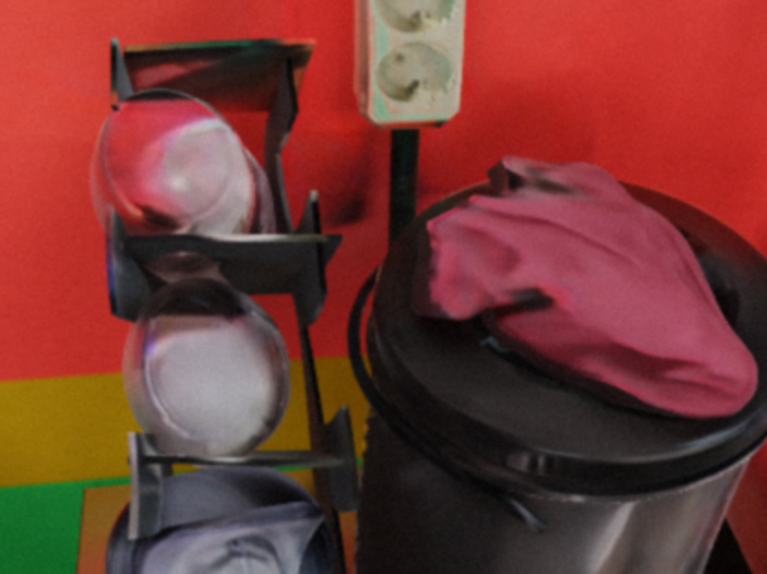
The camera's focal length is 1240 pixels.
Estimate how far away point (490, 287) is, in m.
0.589
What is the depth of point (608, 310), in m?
0.573
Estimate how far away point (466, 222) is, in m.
0.609
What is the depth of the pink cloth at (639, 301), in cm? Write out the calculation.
Real size ~ 15.8 cm
Edge pixels: (447, 212), (752, 354)
Apparent size = sqrt((752 - 447)**2 + (354 - 212)**2) = 336 px
Depth = focal length * real size / apparent size = 1240 * 15.8 / 336 = 58.3 cm
